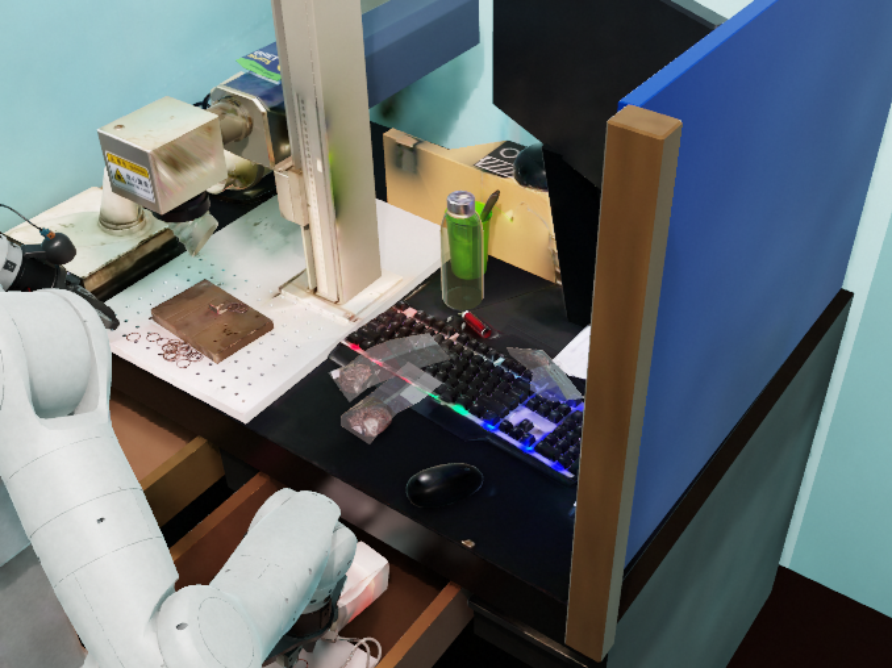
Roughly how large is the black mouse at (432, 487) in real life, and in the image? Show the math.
Real size ≈ 10.1 cm
Opposite edges: (406, 494), (482, 475)
Size in the image = √((482 − 406)² + (494 − 475)²) = 78 px
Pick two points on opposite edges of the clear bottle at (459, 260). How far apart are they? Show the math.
Real size ≈ 6.3 cm
Opposite edges: (441, 260), (482, 260)
Size in the image = 482 − 441 = 41 px
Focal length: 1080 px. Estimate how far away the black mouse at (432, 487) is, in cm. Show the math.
Depth = focal length × real size ÷ size in the image = 1080 × 10.1 ÷ 78 = 139.8 cm
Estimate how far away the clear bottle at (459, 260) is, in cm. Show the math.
Depth = focal length × real size ÷ size in the image = 1080 × 6.3 ÷ 41 = 166.0 cm
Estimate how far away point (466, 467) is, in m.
1.378
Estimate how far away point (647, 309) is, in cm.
89.4
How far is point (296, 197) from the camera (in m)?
1.544
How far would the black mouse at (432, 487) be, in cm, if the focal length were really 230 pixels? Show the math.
Depth = focal length × real size ÷ size in the image = 230 × 10.1 ÷ 78 = 29.8 cm
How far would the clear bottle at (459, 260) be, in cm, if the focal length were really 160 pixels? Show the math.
Depth = focal length × real size ÷ size in the image = 160 × 6.3 ÷ 41 = 24.6 cm
